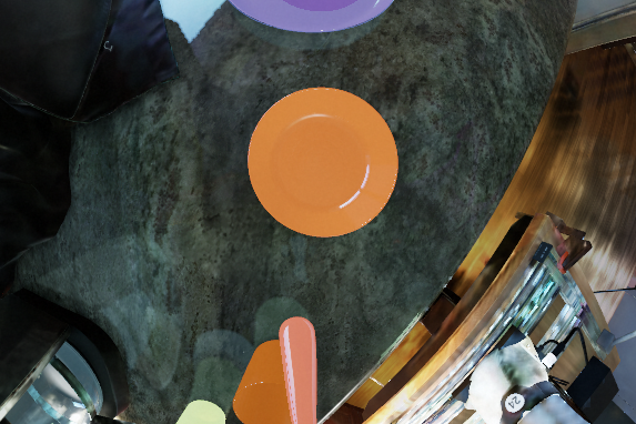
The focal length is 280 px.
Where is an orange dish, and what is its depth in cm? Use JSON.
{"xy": [343, 147], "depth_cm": 25.0}
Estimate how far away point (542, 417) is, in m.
0.252
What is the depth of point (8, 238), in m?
0.234
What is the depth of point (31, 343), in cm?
20.0
